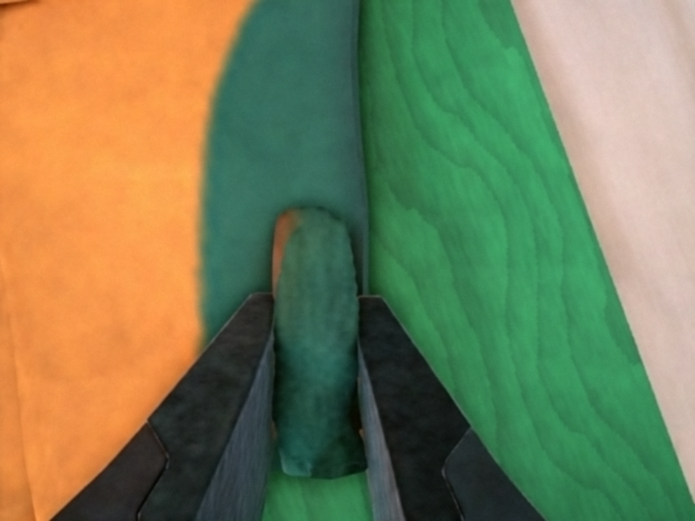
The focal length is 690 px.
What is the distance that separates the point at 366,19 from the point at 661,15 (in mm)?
127

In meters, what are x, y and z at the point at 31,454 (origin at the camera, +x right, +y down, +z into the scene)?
(-0.053, 0.033, 0.116)

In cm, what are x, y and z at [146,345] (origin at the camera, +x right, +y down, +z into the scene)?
(-3.4, 1.4, 11.6)

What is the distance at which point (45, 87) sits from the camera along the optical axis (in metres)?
0.120

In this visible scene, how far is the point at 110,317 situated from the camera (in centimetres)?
11.7

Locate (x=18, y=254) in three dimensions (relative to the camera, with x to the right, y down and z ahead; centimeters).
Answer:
(-5.6, -0.1, 11.7)

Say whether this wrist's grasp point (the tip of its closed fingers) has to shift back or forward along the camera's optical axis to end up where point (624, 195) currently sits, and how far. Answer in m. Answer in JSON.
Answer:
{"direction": "forward", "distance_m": 0.094}

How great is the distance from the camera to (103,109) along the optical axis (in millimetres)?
119

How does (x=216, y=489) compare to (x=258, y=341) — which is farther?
(x=258, y=341)

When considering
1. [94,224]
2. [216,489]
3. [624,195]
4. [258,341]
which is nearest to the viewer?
[216,489]

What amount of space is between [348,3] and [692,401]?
16.0 centimetres

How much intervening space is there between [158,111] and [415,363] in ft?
0.207

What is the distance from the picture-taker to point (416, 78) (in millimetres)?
130

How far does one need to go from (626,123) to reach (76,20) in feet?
0.525

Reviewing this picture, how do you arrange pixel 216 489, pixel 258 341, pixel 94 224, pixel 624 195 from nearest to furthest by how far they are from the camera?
pixel 216 489 < pixel 258 341 < pixel 94 224 < pixel 624 195

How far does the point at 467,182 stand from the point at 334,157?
27 mm

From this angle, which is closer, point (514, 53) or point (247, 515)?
point (247, 515)

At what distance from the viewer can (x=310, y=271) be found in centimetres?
10.2

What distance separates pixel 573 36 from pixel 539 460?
140 mm

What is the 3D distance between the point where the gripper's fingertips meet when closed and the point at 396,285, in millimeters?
20

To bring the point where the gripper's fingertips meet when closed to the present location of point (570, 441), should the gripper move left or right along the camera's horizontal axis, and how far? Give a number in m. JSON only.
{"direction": "right", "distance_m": 0.046}

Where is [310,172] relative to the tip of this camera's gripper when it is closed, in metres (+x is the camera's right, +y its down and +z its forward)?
(-0.001, -0.026, 0.003)

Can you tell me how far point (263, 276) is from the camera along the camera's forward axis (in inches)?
4.60

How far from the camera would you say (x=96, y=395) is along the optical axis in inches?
4.54

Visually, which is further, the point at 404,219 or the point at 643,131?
the point at 643,131

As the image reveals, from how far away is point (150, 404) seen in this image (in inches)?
4.54

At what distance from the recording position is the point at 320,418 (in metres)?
0.099
